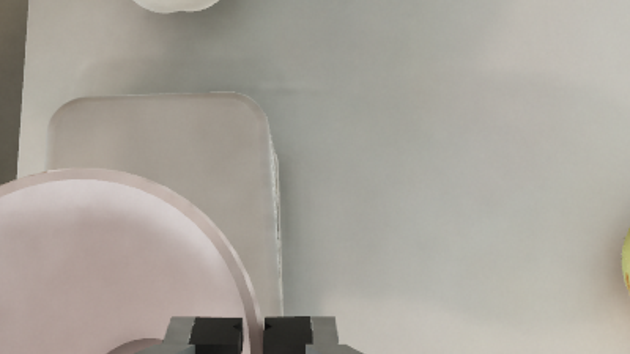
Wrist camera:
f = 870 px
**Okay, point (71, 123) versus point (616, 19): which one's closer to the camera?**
The closer one is point (71, 123).

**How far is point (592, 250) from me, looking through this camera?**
That's 15.8 in.

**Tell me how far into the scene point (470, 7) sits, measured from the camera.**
It's roughly 17.4 in from the lens.

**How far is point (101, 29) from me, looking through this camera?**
It's roughly 16.9 in from the lens.

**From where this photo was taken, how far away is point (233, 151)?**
It's about 13.5 in away.

